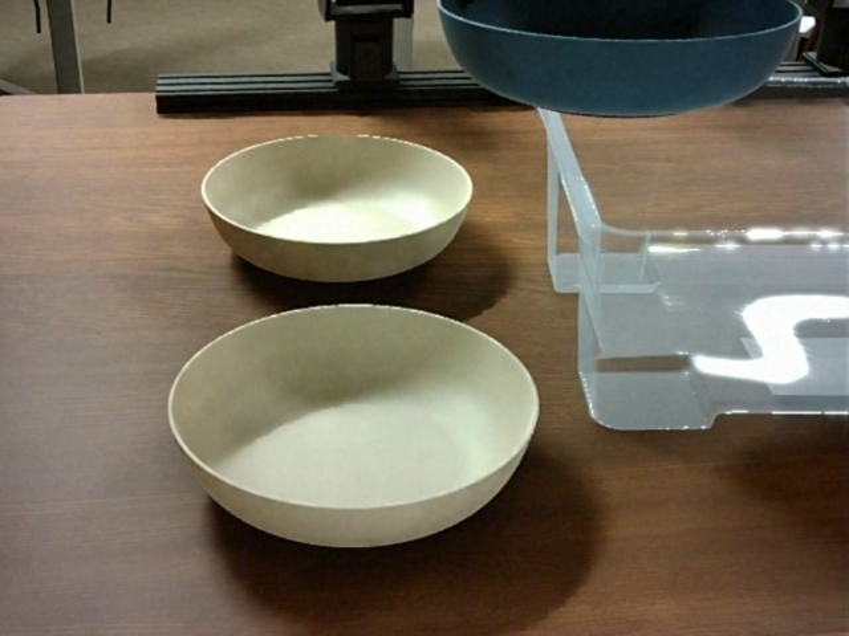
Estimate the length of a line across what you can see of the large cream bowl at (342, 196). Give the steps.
True size ~ 19.6 cm
Edge pixels: (206, 208), (466, 208)
Size in the image = 466 - 206 = 260 px
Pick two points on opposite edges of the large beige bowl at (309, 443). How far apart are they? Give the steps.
True size ~ 20.0 cm
Edge pixels: (171, 425), (534, 425)
Size in the image = 534 - 171 = 363 px
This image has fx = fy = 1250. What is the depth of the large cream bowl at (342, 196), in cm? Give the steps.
Depth = focal length * true size / size in the image = 1250 * 19.6 / 260 = 94.2 cm
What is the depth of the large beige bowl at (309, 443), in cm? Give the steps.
Depth = focal length * true size / size in the image = 1250 * 20.0 / 363 = 68.9 cm
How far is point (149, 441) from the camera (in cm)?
72.8
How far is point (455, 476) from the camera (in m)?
0.697
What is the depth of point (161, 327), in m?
0.842
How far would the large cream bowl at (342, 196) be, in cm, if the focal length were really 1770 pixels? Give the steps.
Depth = focal length * true size / size in the image = 1770 * 19.6 / 260 = 133.4 cm
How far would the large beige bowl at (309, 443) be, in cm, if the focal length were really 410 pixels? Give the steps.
Depth = focal length * true size / size in the image = 410 * 20.0 / 363 = 22.6 cm
